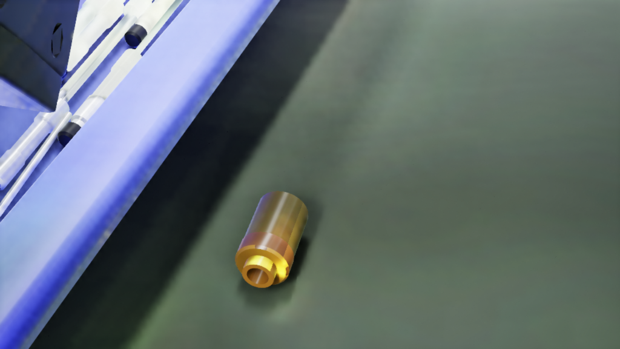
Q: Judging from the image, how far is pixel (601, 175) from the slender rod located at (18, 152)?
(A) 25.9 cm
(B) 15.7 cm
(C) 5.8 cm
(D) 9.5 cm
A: (B) 15.7 cm
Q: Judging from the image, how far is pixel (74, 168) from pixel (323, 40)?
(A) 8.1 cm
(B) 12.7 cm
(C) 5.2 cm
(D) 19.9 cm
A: (B) 12.7 cm
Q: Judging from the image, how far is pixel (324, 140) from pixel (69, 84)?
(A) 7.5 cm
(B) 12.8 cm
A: (A) 7.5 cm
